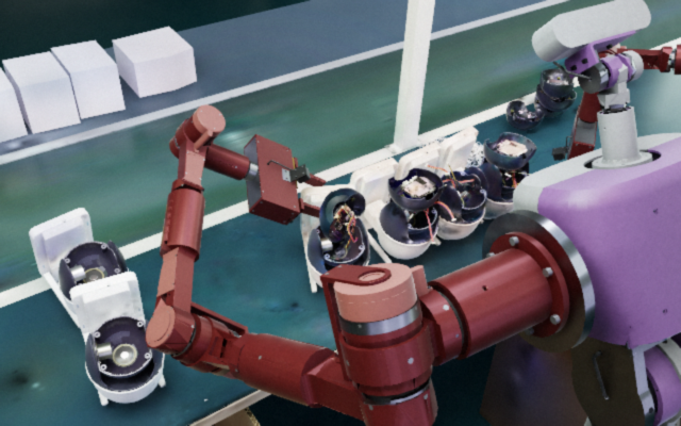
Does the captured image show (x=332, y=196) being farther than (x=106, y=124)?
No

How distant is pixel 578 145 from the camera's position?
1.47 m

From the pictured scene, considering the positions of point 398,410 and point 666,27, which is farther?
point 666,27

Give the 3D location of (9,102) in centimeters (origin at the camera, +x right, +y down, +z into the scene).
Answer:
(-80.0, -26.6, 171.0)

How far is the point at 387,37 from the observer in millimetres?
2272

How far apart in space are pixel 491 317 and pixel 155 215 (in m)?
0.98

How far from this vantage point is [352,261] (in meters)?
1.28

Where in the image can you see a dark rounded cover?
(513, 159)

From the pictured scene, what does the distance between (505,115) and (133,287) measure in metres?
1.14

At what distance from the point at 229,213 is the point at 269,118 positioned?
410 mm

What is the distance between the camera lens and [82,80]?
178.5cm

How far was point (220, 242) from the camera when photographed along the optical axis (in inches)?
58.81

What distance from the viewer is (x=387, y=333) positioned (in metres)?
0.72

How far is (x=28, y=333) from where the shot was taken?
4.229 ft

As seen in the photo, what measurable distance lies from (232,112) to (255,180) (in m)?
0.67

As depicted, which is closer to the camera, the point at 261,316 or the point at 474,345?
the point at 474,345

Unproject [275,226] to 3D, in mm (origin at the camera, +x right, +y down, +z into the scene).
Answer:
(-142, 29, 1538)

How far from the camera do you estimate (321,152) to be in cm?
176.7
